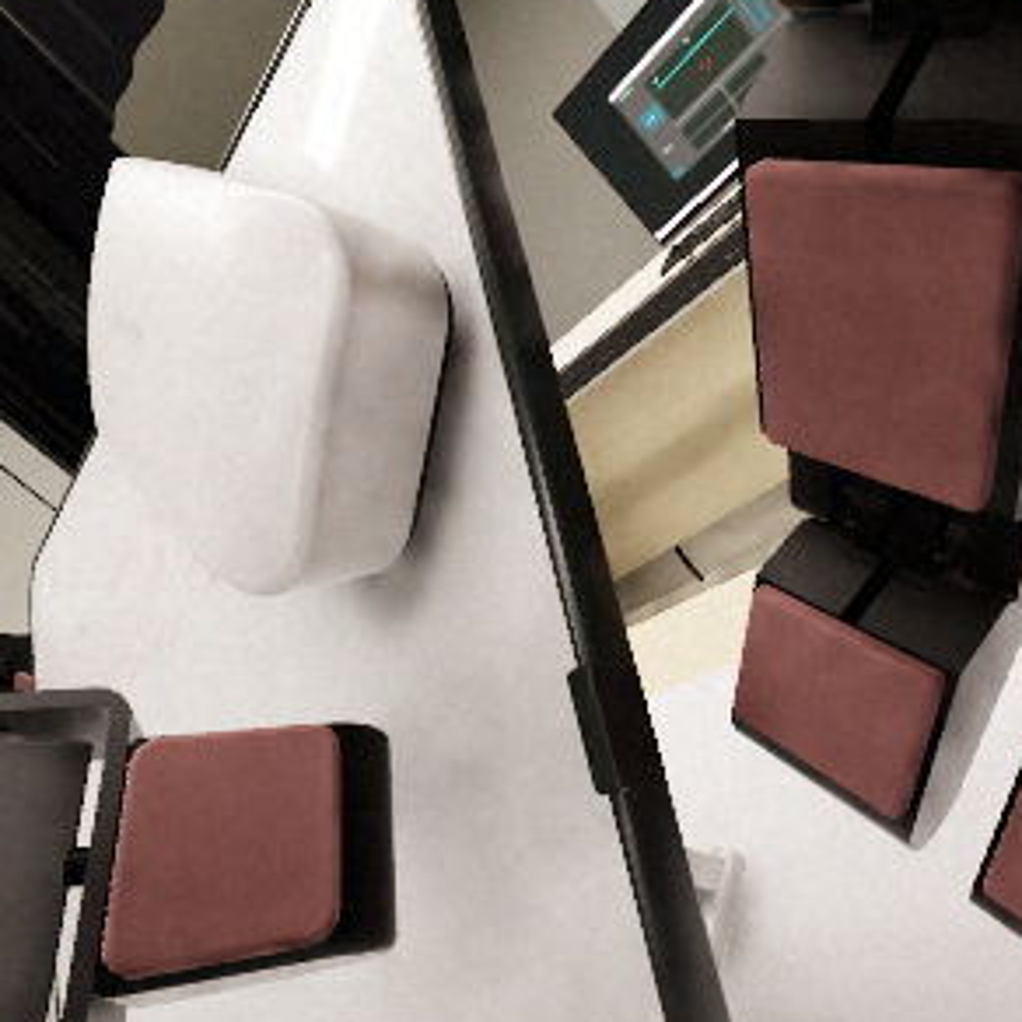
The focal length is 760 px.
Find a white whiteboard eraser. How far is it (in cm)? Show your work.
Position in the image: (323, 400)
Edges: (222, 576), (292, 192)
Apparent size = sqrt((292 - 222)^2 + (576 - 192)^2) = 390 px
True size ≈ 5.4 cm
Distance = focal length * true size / apparent size = 760 * 5.4 / 390 = 10.5 cm
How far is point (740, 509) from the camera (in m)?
1.836
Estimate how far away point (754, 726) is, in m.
0.096
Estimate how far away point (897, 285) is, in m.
0.061
